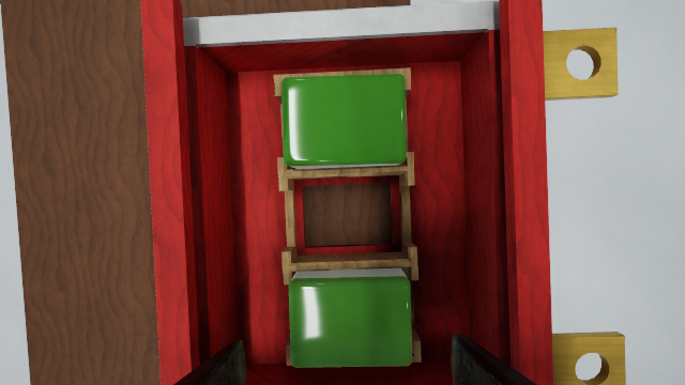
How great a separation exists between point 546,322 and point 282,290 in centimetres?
11.3

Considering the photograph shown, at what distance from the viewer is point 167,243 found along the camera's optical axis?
9.9 centimetres

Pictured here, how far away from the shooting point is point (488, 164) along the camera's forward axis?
0.11 meters

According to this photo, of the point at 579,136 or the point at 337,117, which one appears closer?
the point at 337,117

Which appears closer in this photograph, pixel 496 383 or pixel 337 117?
pixel 496 383

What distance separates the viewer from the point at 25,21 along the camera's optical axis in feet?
0.47

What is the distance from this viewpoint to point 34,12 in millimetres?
144

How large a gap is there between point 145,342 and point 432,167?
0.591 feet

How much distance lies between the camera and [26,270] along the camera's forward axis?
147 mm

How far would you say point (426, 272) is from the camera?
0.454ft

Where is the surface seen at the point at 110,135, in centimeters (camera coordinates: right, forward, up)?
(-12.4, 14.5, 3.1)

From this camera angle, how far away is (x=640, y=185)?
228mm

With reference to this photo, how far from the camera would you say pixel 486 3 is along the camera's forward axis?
0.356 feet

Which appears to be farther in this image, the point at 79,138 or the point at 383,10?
the point at 79,138

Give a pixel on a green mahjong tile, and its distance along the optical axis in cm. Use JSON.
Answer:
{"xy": [371, 334], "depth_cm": 11.3}

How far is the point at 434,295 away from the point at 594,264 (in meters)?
0.19

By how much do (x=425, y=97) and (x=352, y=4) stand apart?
0.06m

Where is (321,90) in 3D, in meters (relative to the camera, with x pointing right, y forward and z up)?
(-0.009, 0.112, 0.042)
